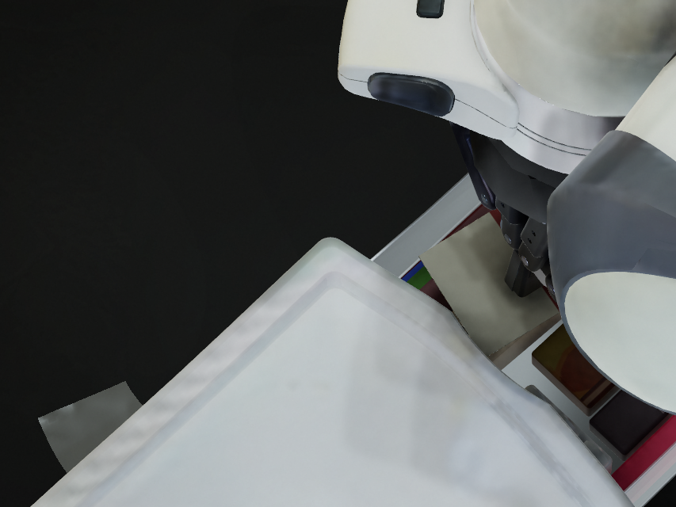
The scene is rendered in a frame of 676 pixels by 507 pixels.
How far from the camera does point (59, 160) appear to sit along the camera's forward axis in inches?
52.02

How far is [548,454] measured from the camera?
107.0cm

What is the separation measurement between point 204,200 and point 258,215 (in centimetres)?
2.8

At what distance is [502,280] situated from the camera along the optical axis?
3.705ft

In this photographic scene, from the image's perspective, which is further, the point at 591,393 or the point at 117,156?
the point at 117,156

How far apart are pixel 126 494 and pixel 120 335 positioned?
214 mm

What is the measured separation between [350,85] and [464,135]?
133mm

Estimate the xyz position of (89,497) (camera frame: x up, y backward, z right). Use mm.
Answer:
(-98, -1077, -99)

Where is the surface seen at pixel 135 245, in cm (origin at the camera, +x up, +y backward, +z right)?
(0.4, -130.1, -9.8)

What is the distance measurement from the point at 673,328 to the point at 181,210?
55.2 centimetres

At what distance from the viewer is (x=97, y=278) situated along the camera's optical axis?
51.03 inches

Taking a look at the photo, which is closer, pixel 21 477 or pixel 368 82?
pixel 368 82

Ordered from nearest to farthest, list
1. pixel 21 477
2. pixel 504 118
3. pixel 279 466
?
pixel 504 118, pixel 279 466, pixel 21 477

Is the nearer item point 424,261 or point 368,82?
point 368,82

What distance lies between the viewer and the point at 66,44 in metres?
1.345

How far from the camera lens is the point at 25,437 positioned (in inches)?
49.93

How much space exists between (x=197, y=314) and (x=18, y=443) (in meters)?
0.105

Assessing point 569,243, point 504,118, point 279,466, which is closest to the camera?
point 569,243

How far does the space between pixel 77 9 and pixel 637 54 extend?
541 mm

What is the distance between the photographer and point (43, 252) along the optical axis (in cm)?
130.3

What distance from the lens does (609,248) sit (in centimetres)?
78.9

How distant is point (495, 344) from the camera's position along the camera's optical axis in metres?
1.122

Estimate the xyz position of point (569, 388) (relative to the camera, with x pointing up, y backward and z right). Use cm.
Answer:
(-5.7, -112.6, 9.7)
